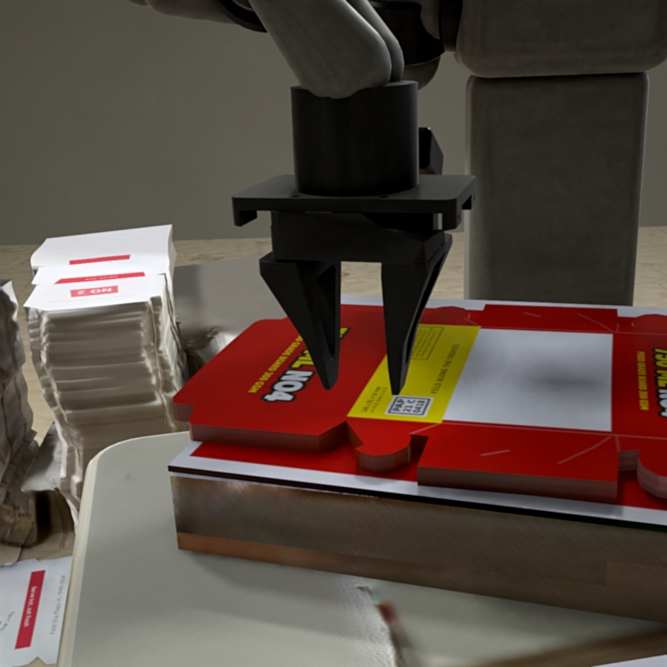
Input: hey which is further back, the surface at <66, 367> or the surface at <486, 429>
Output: surface at <66, 367>
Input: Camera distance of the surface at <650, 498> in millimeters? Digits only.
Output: 412
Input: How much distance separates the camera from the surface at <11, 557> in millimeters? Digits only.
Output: 1805
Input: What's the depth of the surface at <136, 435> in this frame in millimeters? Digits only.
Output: 1377
